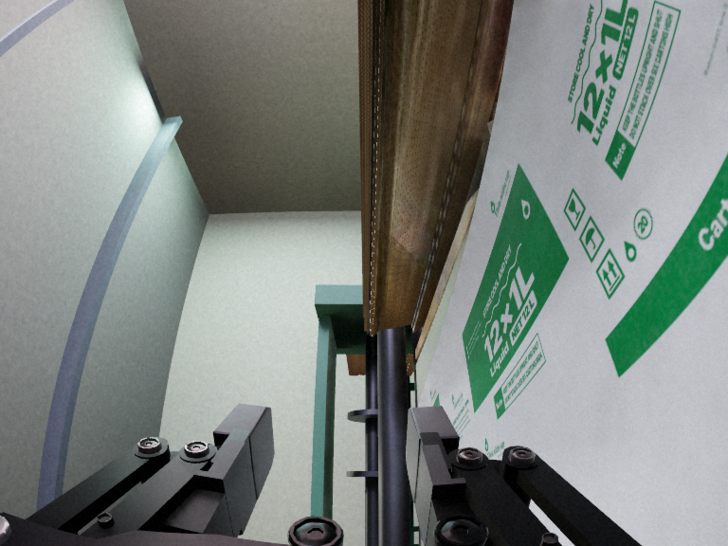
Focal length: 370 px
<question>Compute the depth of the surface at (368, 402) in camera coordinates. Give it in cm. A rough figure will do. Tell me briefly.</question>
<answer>Looks like 169 centimeters.</answer>
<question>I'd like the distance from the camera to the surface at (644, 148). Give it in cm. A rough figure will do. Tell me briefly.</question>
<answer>About 20 centimeters from the camera.</answer>
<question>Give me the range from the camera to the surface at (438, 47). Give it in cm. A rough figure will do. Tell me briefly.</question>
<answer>I'd say 47 centimeters.</answer>
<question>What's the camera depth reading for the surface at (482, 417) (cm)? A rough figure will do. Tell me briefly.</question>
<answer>Roughly 57 centimeters from the viewpoint.</answer>
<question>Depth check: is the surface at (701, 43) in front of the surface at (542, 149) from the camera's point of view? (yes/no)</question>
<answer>Yes</answer>
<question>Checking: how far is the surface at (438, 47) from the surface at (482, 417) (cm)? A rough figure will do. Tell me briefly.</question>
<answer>It's about 58 centimeters.</answer>
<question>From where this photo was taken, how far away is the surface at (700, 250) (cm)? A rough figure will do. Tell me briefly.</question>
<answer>The depth is 15 centimeters.</answer>
